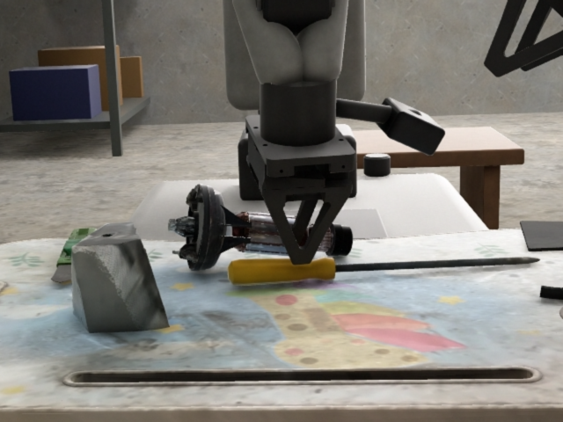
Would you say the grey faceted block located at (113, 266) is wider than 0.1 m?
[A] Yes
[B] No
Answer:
[B]
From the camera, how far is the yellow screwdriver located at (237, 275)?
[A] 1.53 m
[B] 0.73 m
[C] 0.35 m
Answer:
[B]
